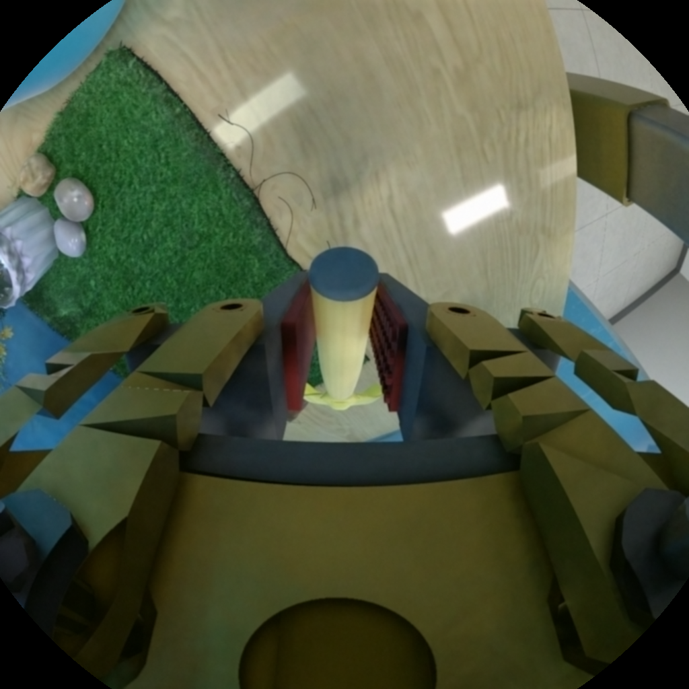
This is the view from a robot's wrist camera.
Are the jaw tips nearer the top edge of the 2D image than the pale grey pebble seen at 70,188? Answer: No.
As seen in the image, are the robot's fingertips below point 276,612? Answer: No.
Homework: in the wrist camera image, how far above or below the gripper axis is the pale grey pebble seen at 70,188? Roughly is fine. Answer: Roughly 9 cm up.
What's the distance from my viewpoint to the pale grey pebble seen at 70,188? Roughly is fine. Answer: Approximately 14 cm.
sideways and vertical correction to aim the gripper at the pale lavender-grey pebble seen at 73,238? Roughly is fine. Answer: Correction is 25 cm left and 5 cm up.
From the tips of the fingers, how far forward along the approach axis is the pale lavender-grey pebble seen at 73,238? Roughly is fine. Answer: Approx. 9 cm.
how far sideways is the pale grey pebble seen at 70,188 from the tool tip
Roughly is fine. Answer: Roughly 23 cm left for the pale grey pebble seen at 70,188.
